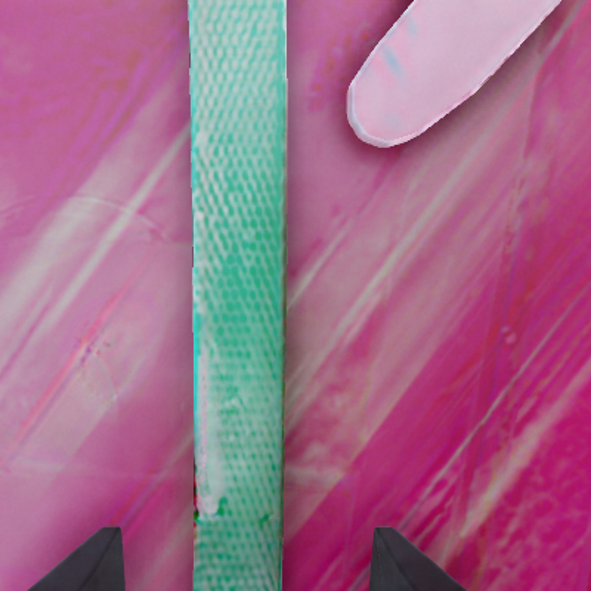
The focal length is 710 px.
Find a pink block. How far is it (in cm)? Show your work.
Location: (443, 45)
Edges: (401, 15), (480, 87)
Size in the image = √((480 - 401)² + (87 - 15)²) = 107 px
Real size ≈ 1.6 cm
Distance = focal length × real size / size in the image = 710 × 1.6 / 107 = 10.6 cm
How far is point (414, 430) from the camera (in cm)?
12.3
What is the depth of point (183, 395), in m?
0.121
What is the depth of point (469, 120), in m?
0.118
